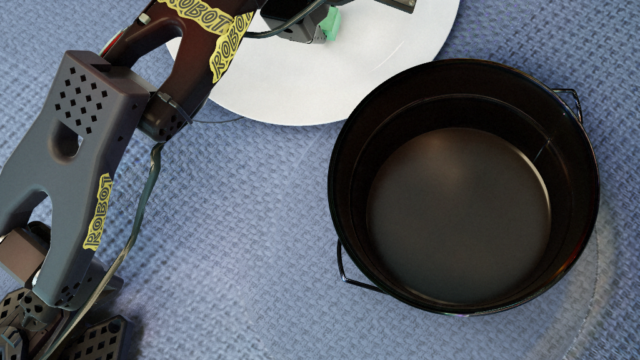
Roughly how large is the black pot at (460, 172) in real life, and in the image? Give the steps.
True span ≈ 17.2 cm
Opposite edges: (327, 187), (600, 187)
Span in the image = 600 - 327 = 273 px
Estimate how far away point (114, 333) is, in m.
0.585
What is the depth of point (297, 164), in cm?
63.5
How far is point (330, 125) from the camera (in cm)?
64.1
